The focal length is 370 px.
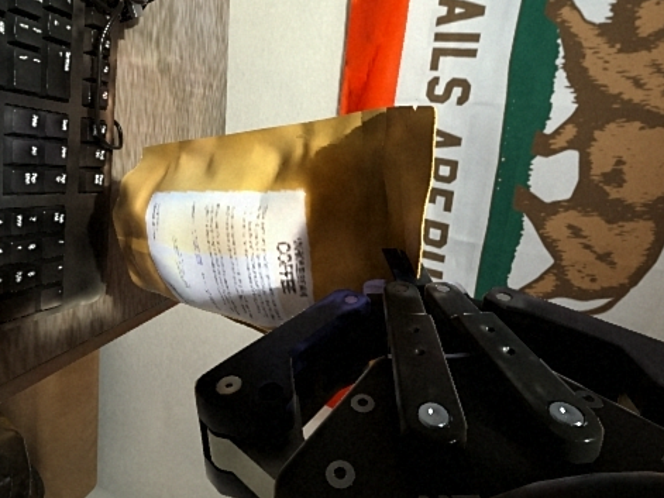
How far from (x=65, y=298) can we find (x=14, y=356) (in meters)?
0.052

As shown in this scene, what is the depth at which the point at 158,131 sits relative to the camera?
35.7cm

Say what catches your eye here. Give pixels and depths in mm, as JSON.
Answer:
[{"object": "golden-brown pouch", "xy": [340, 193], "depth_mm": 170}]

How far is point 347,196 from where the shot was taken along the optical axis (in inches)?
6.70

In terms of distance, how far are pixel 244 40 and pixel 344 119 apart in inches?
30.59

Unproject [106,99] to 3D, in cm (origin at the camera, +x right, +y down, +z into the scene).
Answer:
(-17.4, -11.8, 27.1)

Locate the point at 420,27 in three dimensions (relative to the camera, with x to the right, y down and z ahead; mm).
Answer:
(166, -421, 645)

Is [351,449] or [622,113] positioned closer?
[351,449]

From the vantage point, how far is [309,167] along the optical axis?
171 mm

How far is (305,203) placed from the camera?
0.572ft

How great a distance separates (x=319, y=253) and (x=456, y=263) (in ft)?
1.979

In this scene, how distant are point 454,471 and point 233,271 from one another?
15.7 centimetres

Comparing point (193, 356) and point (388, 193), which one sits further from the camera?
point (193, 356)

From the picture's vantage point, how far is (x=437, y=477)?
0.070 metres

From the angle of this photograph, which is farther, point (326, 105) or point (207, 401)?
point (326, 105)

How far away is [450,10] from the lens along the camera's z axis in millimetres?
614

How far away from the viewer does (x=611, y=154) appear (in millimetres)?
610

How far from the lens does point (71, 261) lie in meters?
0.283
